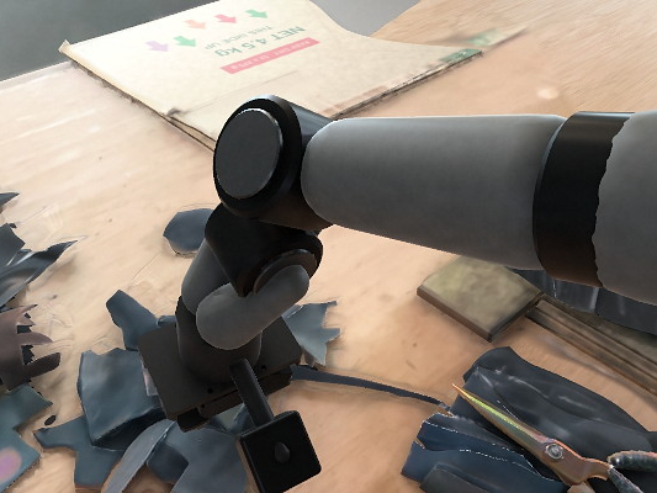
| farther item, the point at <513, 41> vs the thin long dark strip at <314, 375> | point at <513, 41> |
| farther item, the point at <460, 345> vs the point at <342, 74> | point at <342, 74> |
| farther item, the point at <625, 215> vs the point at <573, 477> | point at <573, 477> |
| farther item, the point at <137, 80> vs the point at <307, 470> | point at <137, 80> |
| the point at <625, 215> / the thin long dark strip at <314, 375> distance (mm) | 429 |
